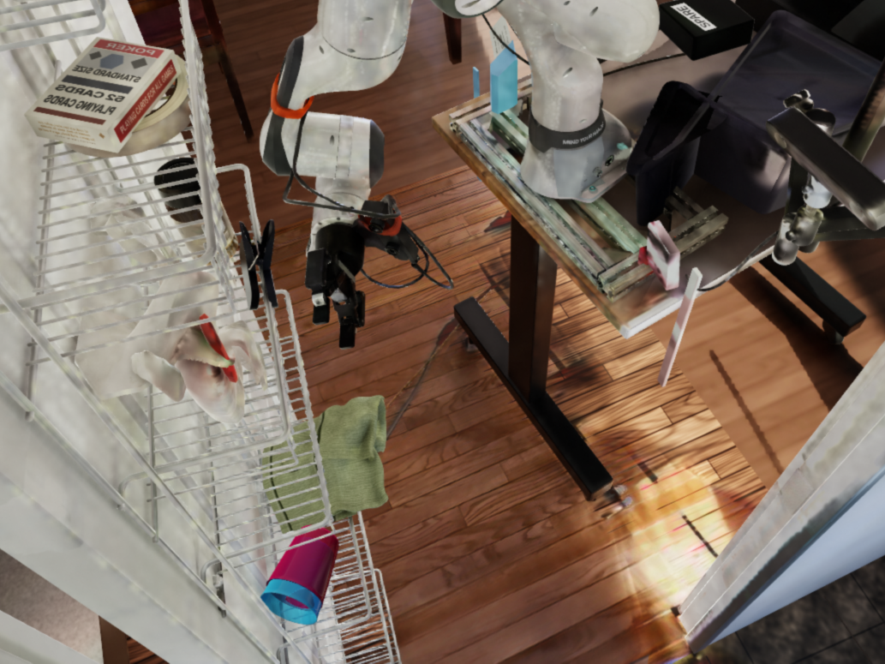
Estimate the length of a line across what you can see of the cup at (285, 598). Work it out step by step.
Physical span ~ 7.3 cm
Endpoints: (265, 588), (318, 615)
Span in pixels = sqrt((318 - 265)**2 + (615 - 588)**2) = 59 px
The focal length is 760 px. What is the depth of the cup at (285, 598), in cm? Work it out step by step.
Distance = focal length * physical span / span in pixels = 760 * 7.3 / 59 = 94.0 cm
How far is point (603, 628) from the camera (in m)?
1.653
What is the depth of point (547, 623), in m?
1.665
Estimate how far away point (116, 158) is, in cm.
72.9
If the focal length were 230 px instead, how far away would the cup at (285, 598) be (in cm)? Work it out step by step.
Distance = focal length * physical span / span in pixels = 230 * 7.3 / 59 = 28.5 cm
